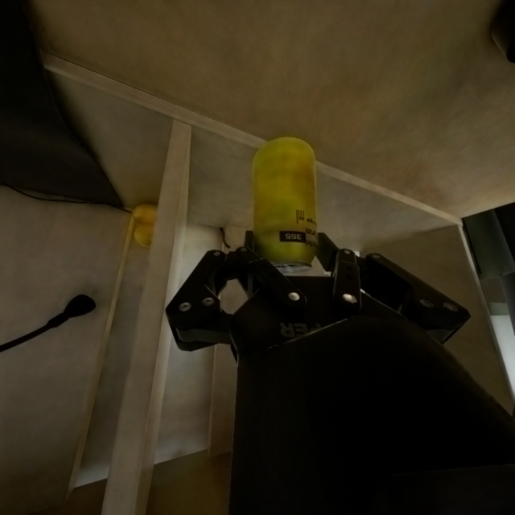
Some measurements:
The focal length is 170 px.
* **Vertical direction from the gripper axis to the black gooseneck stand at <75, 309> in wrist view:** down
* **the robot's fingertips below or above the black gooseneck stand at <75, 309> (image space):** above
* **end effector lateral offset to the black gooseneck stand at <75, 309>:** 28.5cm left
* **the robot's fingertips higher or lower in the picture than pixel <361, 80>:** lower
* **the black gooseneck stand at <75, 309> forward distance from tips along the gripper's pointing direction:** 1.7cm
